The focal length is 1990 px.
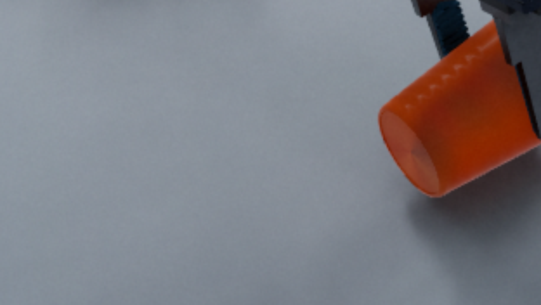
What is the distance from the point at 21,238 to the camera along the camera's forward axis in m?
1.068

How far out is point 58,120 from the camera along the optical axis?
1166mm

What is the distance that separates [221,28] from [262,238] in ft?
0.768

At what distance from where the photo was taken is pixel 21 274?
103.9 cm

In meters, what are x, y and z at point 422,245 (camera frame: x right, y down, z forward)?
(0.075, 0.046, 0.982)

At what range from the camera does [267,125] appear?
3.640 feet

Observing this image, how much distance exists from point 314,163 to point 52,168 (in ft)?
0.512

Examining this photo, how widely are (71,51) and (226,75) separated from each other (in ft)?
0.392

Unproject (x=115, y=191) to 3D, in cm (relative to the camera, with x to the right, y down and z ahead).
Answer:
(-8.5, 2.1, 108.7)

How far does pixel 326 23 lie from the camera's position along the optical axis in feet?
3.916

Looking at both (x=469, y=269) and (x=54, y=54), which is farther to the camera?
(x=54, y=54)

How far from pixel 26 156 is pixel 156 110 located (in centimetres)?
7.9

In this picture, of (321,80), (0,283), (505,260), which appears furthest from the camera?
(321,80)

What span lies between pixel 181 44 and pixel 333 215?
0.761 feet

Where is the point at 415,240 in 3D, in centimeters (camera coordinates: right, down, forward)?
(7.2, 4.4, 98.7)

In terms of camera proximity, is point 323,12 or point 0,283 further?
point 323,12

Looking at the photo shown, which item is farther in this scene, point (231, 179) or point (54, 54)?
point (54, 54)

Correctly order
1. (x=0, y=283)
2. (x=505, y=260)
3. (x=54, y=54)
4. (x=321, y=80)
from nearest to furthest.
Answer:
(x=505, y=260), (x=0, y=283), (x=321, y=80), (x=54, y=54)

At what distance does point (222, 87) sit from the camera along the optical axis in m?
1.156

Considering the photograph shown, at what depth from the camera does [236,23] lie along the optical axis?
3.998ft

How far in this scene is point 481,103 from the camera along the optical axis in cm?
97.2

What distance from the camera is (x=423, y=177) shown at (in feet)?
3.263

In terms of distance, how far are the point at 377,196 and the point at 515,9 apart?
0.167 m
